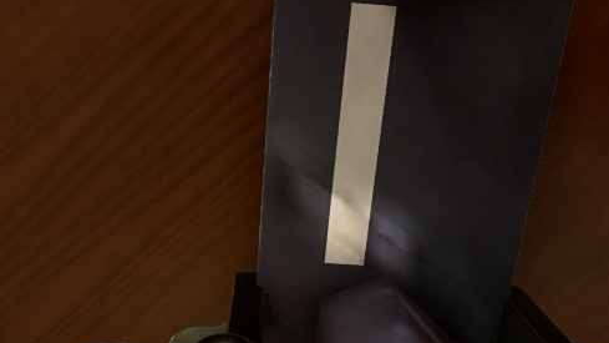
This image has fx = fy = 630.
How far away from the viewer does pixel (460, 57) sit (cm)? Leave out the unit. 13.7
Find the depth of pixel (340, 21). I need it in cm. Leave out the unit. 13.4
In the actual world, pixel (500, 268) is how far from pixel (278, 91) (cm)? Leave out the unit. 6.7
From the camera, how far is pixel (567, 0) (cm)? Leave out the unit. 13.6
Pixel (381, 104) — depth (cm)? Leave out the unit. 13.8
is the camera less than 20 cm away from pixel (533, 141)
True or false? true
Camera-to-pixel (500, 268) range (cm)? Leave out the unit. 15.0
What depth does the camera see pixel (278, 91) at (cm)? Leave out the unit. 13.6
